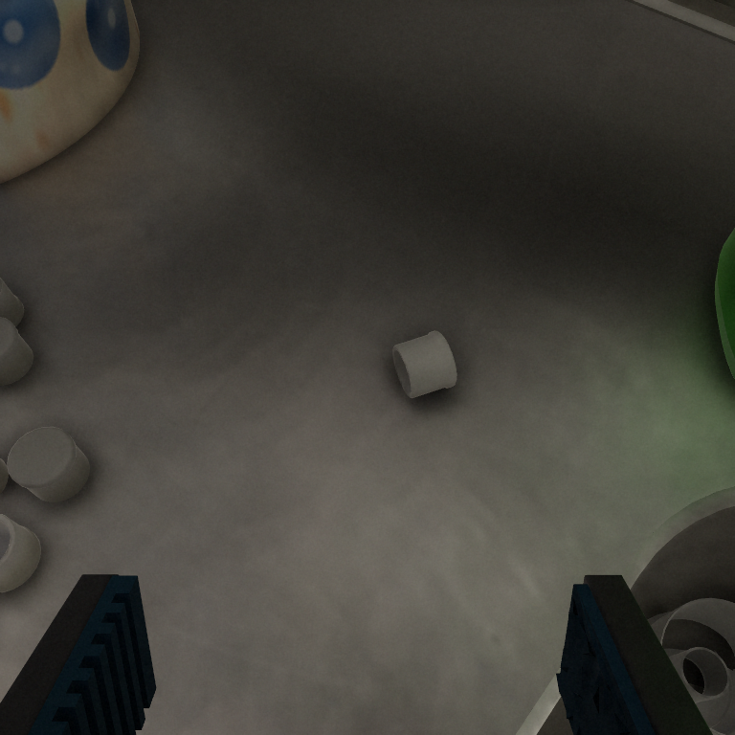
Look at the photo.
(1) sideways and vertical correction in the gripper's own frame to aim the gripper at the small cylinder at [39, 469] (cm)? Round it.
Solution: left 10, down 3
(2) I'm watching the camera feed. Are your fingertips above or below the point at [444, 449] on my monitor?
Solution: Below
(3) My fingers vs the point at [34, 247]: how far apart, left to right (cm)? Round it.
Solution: left 14
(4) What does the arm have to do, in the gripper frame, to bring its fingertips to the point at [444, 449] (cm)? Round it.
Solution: right 3, down 3, forward 12
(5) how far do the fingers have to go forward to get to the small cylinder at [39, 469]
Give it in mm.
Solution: 95
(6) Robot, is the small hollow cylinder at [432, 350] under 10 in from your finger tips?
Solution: Yes
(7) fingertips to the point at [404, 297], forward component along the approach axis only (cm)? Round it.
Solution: 17
